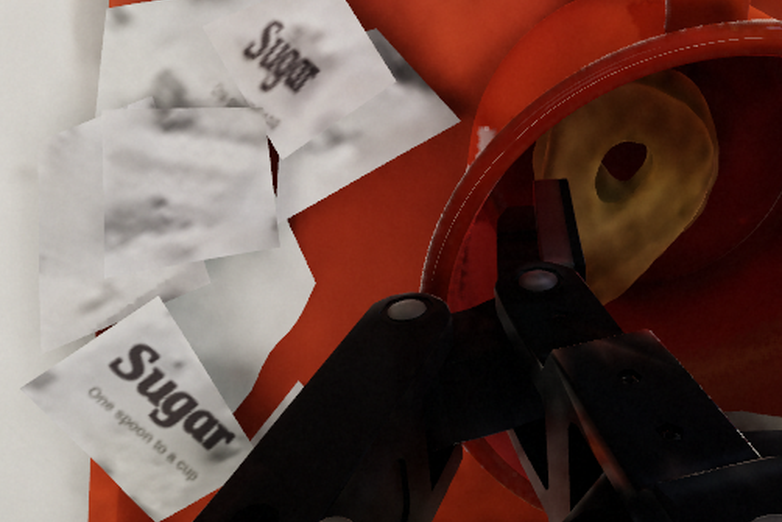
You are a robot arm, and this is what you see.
Q: How much space is there between your fingertips and the sachet near <206, 209>? Use m.
A: 0.102 m
Q: How far are the tips of the gripper jaws from point <106, 365>? Use m.
A: 0.134 m
Q: Operator question: how far should I jog the arm left/right and up/down to center on point <427, 229>? Use m.
A: Left: 0.051 m / down: 0.021 m
